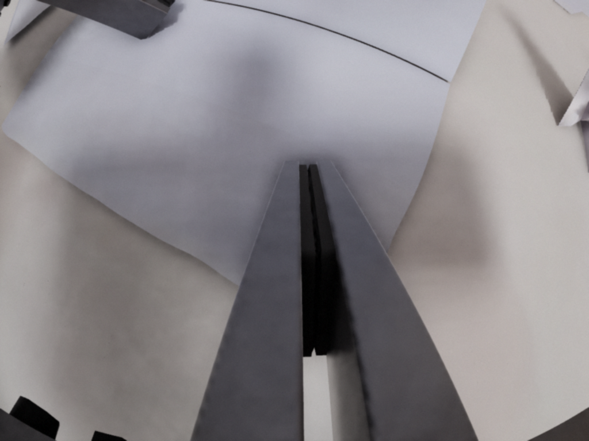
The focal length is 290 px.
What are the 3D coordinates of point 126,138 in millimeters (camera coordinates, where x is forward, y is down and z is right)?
(96, -31, -64)

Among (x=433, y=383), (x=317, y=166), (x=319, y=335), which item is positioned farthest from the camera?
(x=317, y=166)

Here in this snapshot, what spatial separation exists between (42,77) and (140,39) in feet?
0.22

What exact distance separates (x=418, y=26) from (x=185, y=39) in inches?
3.82

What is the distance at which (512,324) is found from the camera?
0.273ft

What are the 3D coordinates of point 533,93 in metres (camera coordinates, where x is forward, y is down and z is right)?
(0.099, -0.062, 0.117)

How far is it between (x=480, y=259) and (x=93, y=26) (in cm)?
21.5

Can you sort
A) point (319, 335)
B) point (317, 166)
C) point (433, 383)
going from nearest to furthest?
point (433, 383)
point (319, 335)
point (317, 166)

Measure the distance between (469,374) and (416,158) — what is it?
7.9cm

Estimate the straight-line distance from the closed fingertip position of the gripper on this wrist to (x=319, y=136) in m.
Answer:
0.03

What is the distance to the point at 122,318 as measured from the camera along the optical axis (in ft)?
0.28

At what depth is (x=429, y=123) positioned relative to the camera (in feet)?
0.31

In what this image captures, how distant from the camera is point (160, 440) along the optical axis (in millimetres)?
79

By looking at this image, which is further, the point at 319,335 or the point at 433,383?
the point at 319,335

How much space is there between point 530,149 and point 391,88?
0.07m

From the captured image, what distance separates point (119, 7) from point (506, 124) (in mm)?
168

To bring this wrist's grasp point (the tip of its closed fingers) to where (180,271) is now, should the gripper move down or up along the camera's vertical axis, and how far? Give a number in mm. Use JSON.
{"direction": "down", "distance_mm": 22}

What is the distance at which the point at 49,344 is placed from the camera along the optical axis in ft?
0.28

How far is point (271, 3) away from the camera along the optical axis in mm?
103

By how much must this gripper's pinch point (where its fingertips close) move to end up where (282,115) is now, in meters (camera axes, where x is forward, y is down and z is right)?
(0.012, -0.031, -0.008)

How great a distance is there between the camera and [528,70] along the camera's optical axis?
0.334 ft

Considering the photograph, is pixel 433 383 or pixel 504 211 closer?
pixel 433 383

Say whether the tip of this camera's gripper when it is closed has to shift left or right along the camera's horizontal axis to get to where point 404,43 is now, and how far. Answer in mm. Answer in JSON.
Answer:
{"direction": "right", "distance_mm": 40}

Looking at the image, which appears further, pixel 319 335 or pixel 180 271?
pixel 180 271

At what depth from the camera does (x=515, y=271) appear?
87 millimetres

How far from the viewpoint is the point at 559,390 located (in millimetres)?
76

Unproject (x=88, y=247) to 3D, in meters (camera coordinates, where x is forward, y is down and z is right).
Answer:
(0.091, 0.010, -0.078)
